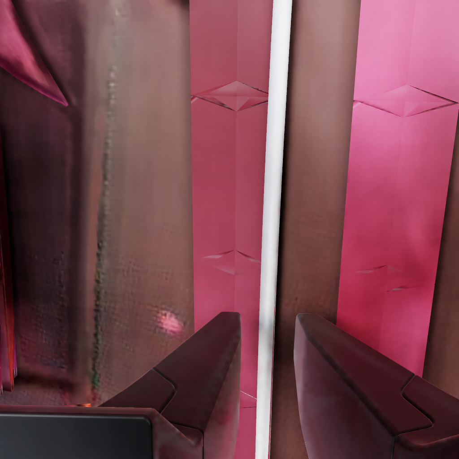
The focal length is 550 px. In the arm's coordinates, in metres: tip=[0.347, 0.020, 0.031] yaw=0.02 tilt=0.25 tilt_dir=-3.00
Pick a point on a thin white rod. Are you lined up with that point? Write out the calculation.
Thin white rod: pixel (270, 242)
Spot straight below the gripper: (277, 311)
Gap right in the image ≈ -0.002 m
Gap up in the image ≈ 0.018 m
Image right, in the arm's axes = (cos(yaw), sin(yaw)) = (cos(0.02), sin(0.02)) = (1.000, 0.020)
Image up, in the arm's axes = (-sin(yaw), cos(yaw)) = (-0.020, 1.000)
Move = gap right × image right + gap up × image up = -0.002 × (1.000, 0.020) + 0.018 × (-0.020, 1.000) = (-0.002, 0.018) m
Goal = tip + move = (0.347, 0.020) + (-0.002, 0.018) = (0.345, 0.038) m
Length of the move = √((-0.002)² + 0.018²) = 0.018 m
Lined up (within 0.02 m)? 0.018 < 0.02, so yes
